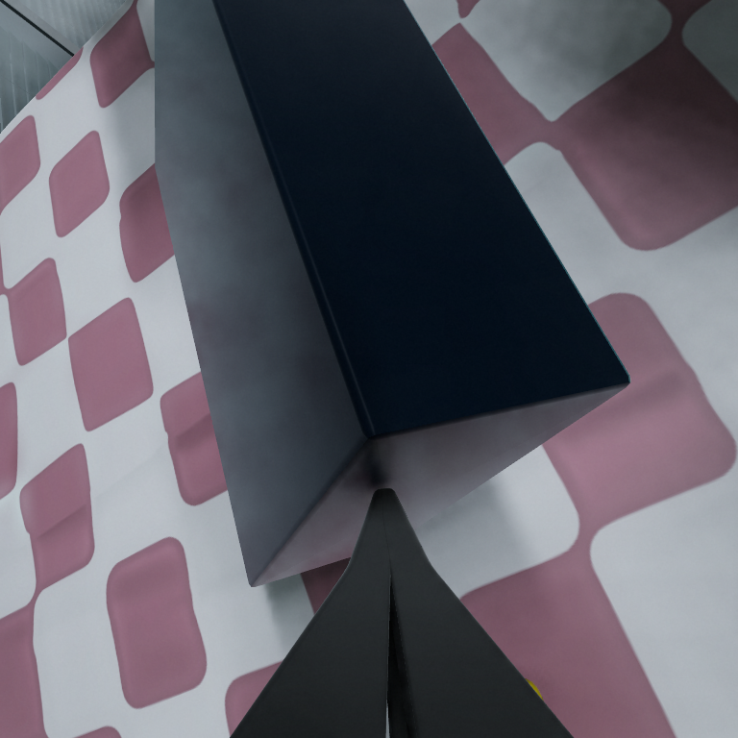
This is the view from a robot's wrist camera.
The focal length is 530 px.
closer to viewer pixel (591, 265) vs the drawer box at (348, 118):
The drawer box at (348, 118).
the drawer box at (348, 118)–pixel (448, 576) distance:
19 centimeters.
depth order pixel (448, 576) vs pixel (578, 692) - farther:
Pixel (448, 576).
